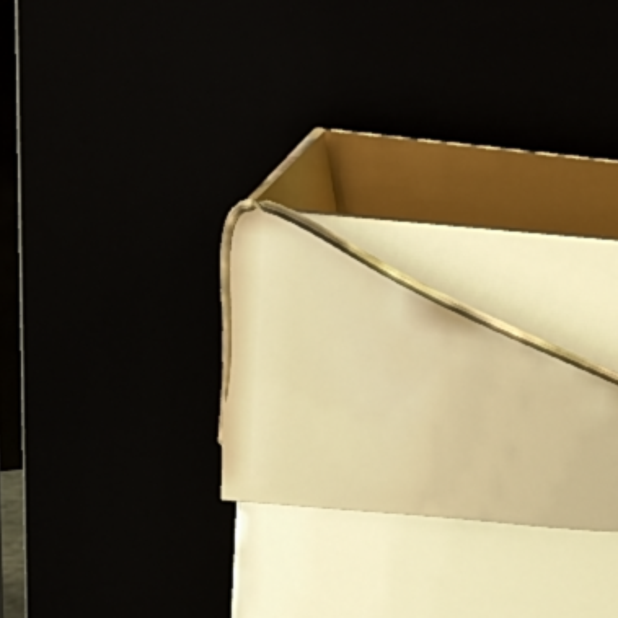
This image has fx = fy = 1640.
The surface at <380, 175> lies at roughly 0.526m from the camera.
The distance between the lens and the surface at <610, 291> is 0.466m.
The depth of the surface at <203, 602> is 0.640m.
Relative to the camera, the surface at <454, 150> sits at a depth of 0.521m.
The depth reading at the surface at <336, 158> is 0.525m.
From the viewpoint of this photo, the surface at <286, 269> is 0.463m away.
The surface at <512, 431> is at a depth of 0.471m.
